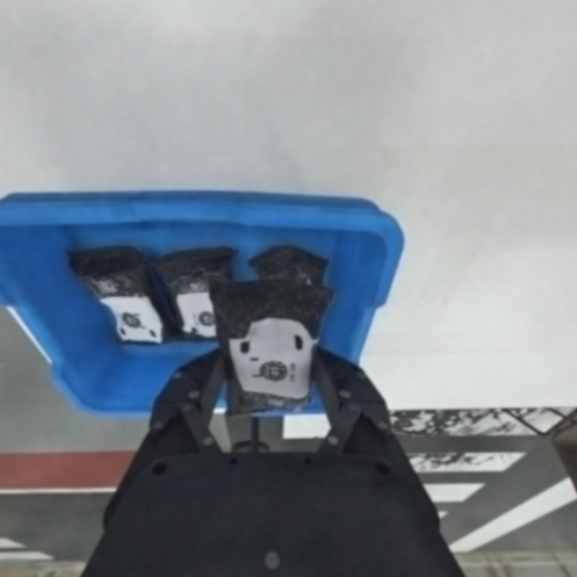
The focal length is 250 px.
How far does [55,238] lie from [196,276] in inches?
5.20

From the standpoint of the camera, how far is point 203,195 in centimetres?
19.9

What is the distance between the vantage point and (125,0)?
0.629 feet

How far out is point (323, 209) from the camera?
0.577ft

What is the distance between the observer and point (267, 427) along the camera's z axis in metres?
1.850

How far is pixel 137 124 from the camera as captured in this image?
0.743 feet

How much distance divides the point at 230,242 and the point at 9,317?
1683mm

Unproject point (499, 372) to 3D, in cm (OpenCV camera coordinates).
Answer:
(36.8, 15.3, 45.8)

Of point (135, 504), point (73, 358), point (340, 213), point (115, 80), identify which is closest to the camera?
point (135, 504)

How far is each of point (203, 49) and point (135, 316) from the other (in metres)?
0.243

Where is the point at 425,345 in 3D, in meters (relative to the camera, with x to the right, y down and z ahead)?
(0.214, 0.095, 0.407)

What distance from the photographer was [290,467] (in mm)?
69

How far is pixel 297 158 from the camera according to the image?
10.05 inches

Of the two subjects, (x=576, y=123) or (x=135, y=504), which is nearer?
(x=135, y=504)

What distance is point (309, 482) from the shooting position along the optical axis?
0.065 m

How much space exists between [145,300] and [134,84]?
0.185 meters

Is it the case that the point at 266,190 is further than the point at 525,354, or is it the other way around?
the point at 525,354
